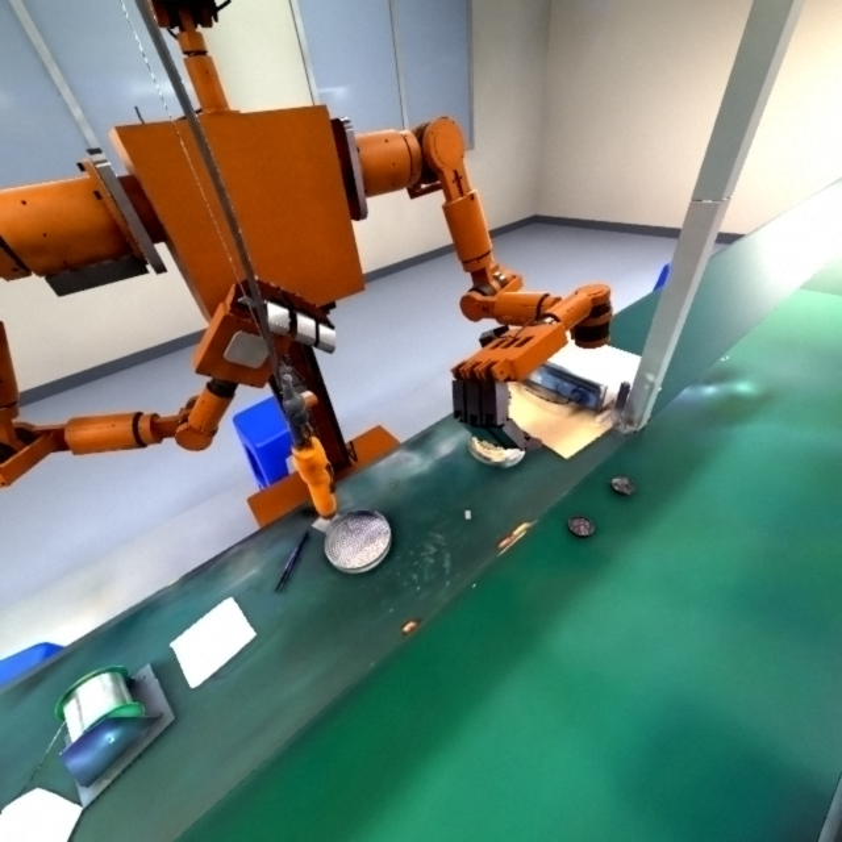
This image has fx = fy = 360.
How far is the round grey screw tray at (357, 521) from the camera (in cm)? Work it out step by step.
Real span ≈ 11.7 cm
Edge pixels: (333, 565), (382, 516)
Apparent span = √((382 − 333)² + (565 − 516)²) = 69 px
Depth = focal length × real span / apparent span = 360 × 11.7 / 69 = 61.0 cm
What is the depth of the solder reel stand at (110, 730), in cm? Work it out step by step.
Real span ≈ 11.7 cm
Edge pixels: (68, 688), (136, 756)
Apparent span = √((136 − 68)² + (756 − 688)²) = 96 px
Depth = focal length × real span / apparent span = 360 × 11.7 / 96 = 43.9 cm
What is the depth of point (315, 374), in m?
1.04
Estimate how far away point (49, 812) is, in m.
0.41
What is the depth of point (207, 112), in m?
0.53
